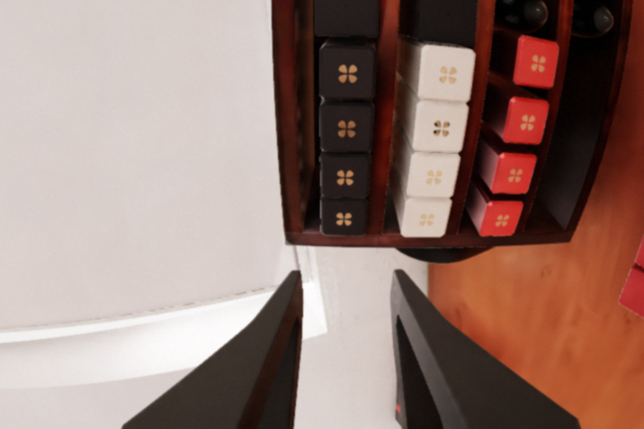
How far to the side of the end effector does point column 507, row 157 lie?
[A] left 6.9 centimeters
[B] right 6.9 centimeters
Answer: B
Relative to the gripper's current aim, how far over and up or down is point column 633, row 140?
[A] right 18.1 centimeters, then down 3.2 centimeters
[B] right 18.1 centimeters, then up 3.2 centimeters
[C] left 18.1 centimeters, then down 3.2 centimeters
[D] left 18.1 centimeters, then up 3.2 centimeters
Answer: B
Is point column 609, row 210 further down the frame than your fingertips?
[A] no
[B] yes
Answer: A
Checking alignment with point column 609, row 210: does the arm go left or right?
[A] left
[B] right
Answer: B
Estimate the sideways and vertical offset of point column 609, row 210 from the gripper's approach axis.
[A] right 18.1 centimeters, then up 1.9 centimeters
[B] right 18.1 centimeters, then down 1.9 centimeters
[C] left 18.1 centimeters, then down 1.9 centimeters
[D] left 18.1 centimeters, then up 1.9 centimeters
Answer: B
